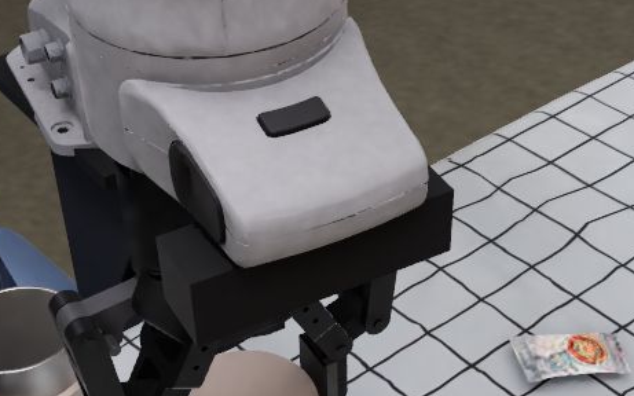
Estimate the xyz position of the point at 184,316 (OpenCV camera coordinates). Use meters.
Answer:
(-0.040, 0.036, 0.367)

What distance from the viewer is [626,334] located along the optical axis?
0.744 meters

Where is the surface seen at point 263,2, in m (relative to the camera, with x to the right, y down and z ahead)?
(-0.015, -0.056, 0.355)

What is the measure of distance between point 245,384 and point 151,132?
0.600ft

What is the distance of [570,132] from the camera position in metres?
0.925

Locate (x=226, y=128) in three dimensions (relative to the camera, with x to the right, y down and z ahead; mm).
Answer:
(-26, -20, 356)

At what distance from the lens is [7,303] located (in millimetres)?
537

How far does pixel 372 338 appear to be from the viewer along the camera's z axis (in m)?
0.746

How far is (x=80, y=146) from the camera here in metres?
0.902

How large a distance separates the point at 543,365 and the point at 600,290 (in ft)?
0.298

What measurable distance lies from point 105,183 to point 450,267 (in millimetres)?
256

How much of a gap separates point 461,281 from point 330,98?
0.437 m

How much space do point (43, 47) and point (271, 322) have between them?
1.691ft

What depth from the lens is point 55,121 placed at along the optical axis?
0.926 meters

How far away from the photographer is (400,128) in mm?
365

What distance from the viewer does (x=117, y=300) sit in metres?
0.442

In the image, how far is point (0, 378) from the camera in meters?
0.493

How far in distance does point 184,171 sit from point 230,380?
0.182 metres
